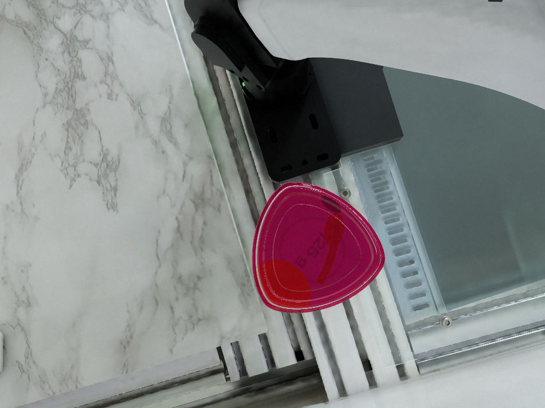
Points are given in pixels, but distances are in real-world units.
(1) Between the spot at pixel 337,158 and the spot at pixel 237,242, what's the distance?
Solution: around 12.7 centimeters
(2) Looking at this photo, what's the depth of the spot at pixel 337,158?
Solution: around 38.6 centimeters
(3) Tell me the distance from the viewpoint to the spot at pixel 210,157.
Solution: around 41.9 centimeters
(4) If I'm looking through this camera, how far away is the spot at pixel 240,228?
Solution: around 42.6 centimeters
(5) i need the depth for the spot at pixel 24,18
Solution: around 44.9 centimeters
(6) Does the spot at pixel 176,309 lie beyond 20 centimeters of the camera? Reply YES or NO.
Solution: YES
